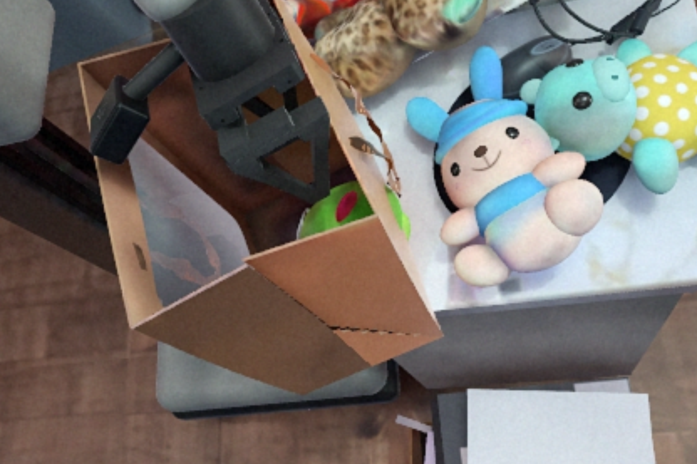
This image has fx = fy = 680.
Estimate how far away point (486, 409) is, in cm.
106.2
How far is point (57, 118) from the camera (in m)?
1.97
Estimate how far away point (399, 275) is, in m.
0.47
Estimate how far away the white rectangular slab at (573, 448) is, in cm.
95.8
